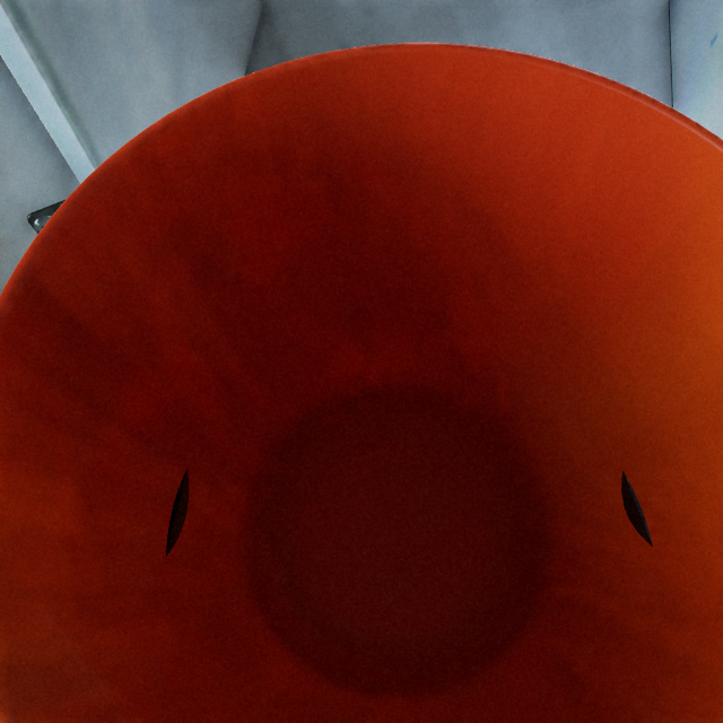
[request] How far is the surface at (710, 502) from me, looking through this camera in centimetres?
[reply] 7.7 centimeters
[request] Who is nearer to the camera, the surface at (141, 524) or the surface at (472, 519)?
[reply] the surface at (141, 524)
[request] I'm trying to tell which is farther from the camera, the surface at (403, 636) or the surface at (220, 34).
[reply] the surface at (220, 34)
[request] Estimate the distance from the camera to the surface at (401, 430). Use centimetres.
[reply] 13.7 centimeters
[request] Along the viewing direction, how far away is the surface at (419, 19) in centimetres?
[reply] 38.7 centimeters
